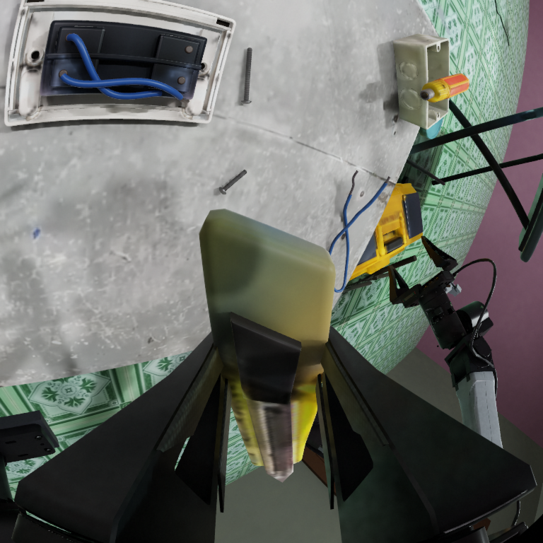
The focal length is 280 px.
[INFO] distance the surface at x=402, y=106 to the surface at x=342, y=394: 316 mm
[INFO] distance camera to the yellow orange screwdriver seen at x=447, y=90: 196 mm
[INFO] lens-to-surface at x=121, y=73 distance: 94 mm
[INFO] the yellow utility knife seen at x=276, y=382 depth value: 86 mm
